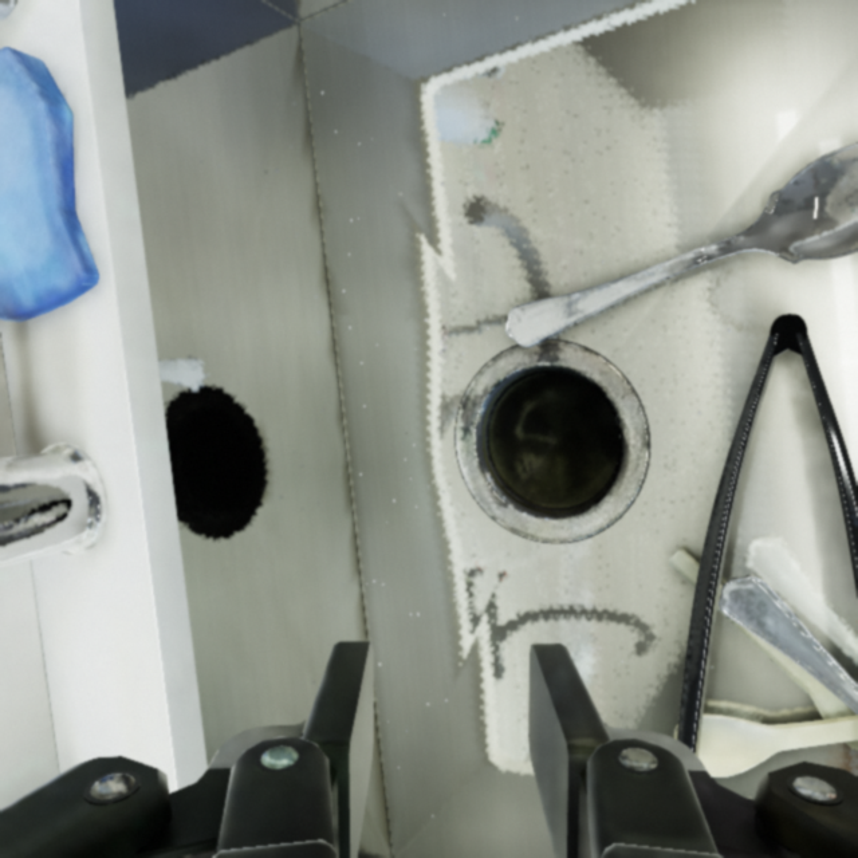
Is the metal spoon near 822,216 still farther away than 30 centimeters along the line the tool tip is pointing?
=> nope
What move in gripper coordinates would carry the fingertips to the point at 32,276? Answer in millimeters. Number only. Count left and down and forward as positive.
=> 190, -99, 218
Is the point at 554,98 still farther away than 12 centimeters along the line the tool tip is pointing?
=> yep
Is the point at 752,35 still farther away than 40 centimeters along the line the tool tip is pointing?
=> nope
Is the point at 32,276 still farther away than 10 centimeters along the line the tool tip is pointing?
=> yep
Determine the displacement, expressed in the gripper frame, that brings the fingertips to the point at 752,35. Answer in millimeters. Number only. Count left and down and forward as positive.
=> -151, -214, 235
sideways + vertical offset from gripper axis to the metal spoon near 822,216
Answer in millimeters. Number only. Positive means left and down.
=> -180, -127
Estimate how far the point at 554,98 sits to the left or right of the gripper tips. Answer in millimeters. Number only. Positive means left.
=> -65
